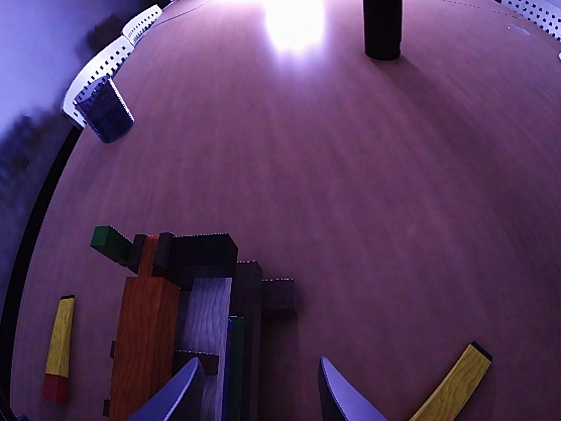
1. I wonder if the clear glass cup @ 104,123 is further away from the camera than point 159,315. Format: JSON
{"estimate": true}
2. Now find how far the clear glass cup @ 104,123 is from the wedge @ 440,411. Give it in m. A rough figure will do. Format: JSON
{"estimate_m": 0.56}
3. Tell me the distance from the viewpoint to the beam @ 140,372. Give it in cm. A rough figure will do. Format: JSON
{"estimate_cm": 11}
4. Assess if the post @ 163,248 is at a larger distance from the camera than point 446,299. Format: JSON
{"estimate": false}
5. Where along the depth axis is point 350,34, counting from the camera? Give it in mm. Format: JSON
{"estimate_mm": 508}
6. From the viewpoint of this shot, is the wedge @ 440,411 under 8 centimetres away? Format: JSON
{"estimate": false}
